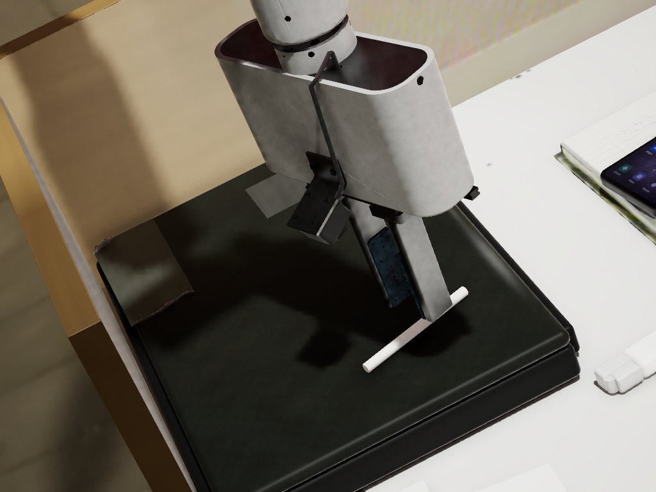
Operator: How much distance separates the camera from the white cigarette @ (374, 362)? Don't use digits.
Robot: one hundred thirteen centimetres
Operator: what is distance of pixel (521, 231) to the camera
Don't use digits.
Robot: one hundred twenty-seven centimetres
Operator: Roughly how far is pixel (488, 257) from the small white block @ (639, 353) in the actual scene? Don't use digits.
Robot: fourteen centimetres
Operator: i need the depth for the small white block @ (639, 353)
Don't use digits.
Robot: one hundred ten centimetres
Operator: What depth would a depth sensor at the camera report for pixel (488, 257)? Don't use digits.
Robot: one hundred nineteen centimetres
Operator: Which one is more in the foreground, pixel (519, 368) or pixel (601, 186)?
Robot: pixel (519, 368)
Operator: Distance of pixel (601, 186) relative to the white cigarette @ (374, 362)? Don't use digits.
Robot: twenty-five centimetres
